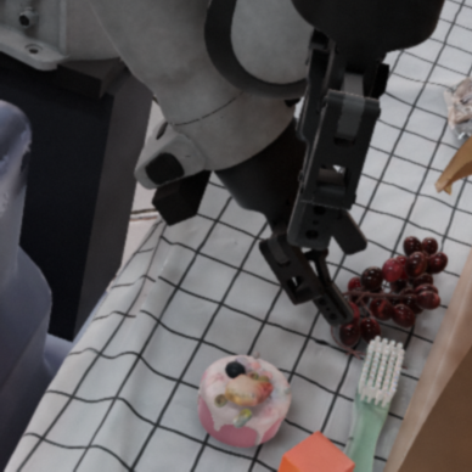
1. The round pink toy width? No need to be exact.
3 inches.
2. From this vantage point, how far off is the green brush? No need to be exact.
42 inches.
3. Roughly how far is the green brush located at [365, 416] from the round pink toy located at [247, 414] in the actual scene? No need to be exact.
5 inches.
